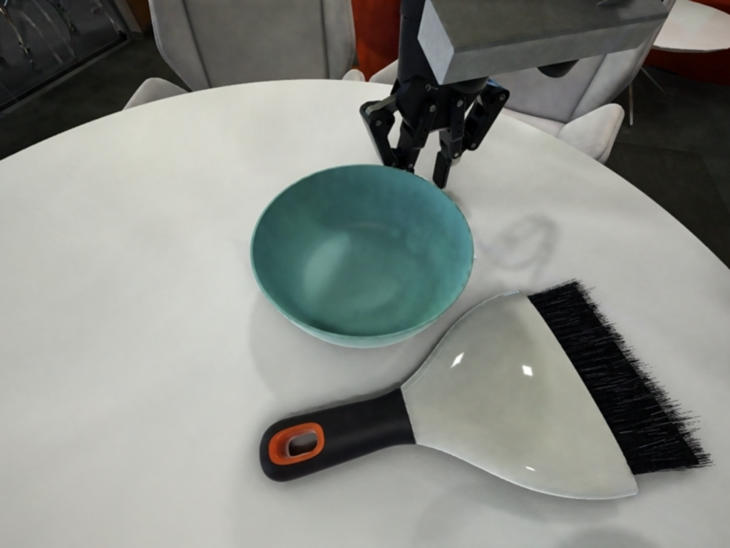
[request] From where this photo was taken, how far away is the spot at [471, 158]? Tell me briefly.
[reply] Roughly 39.6 centimeters from the viewpoint.
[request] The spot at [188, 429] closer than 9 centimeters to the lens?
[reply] No
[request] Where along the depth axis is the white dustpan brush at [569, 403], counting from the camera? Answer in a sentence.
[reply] The white dustpan brush at [569, 403] sits about 20.3 centimeters away.
